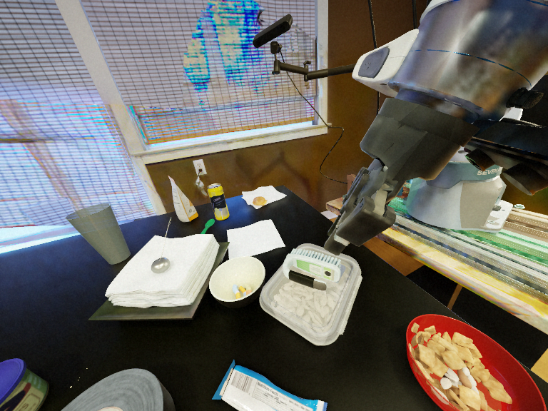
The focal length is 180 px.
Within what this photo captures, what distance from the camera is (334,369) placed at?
0.266 metres

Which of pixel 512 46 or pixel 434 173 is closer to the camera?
pixel 512 46

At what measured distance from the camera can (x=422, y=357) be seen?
0.774 ft

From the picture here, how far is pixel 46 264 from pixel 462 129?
1.043 meters

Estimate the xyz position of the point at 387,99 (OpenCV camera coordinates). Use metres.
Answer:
(0.103, -0.096, 0.161)

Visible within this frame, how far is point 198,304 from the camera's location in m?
0.342

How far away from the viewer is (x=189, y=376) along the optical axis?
27.9cm

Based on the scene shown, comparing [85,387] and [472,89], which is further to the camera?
[85,387]

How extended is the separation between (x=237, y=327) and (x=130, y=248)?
521 mm

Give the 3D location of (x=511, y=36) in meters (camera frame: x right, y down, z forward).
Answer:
(0.133, -0.094, 0.099)

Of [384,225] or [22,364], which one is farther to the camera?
[22,364]

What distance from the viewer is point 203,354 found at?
0.303 m

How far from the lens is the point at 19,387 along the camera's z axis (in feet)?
0.820

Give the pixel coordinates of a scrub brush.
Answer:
(305, 258)

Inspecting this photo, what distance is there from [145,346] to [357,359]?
0.369 metres

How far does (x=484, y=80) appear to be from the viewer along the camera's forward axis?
0.109 meters

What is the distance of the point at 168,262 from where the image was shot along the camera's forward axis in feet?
1.276

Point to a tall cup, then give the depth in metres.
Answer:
[106, 231], 0.505 metres

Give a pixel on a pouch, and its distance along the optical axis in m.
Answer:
(184, 212), 0.704 m

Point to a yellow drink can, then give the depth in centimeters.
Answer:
(212, 190), 65.3 centimeters

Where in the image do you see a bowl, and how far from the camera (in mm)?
[254, 272], 412 mm

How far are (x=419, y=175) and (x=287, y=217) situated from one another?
1.772 feet
